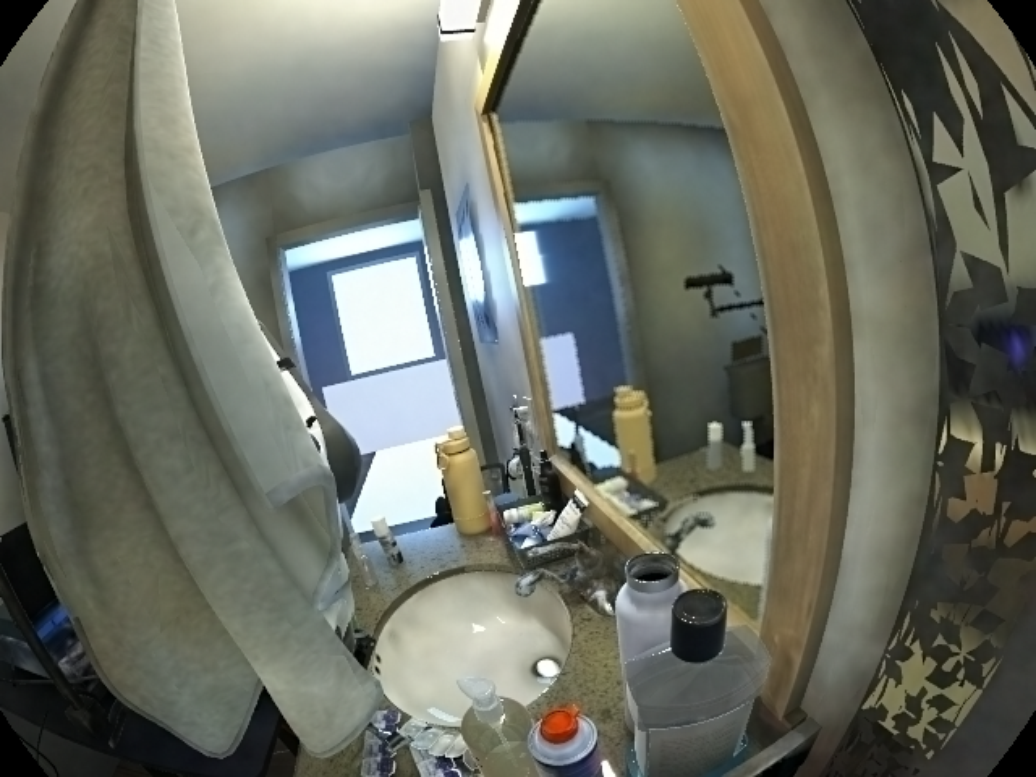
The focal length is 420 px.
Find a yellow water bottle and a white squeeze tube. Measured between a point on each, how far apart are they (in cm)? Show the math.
Yellow water bottle: at (465, 489), depth ≈ 94.2 cm
White squeeze tube: at (567, 523), depth ≈ 77.7 cm
Offset across the image ≈ 21.8 cm
Depth offset = 94.2 - 77.7 = 16.5 cm
Total distance = sqrt(offset across the image^2 + depth offset^2) = sqrt(21.8^2 + 16.5^2) = 27.3 cm
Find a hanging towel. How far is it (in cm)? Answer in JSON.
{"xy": [118, 429], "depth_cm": 12.7}
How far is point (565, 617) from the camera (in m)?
0.69
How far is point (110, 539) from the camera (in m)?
0.12
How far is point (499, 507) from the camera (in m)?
0.98
